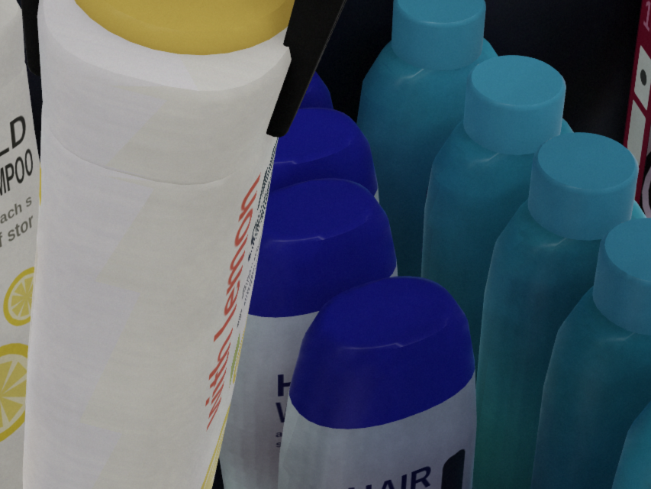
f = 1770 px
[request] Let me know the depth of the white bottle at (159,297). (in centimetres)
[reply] 32.3
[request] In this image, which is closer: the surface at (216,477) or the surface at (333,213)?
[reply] surface at (333,213)
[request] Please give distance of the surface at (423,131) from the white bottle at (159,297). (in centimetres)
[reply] 36.5
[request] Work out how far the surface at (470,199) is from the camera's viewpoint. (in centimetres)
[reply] 63.1
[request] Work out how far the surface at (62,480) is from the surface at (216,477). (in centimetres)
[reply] 33.3
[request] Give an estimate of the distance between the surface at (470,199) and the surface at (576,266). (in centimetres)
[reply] 5.7
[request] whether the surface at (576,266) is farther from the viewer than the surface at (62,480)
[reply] yes
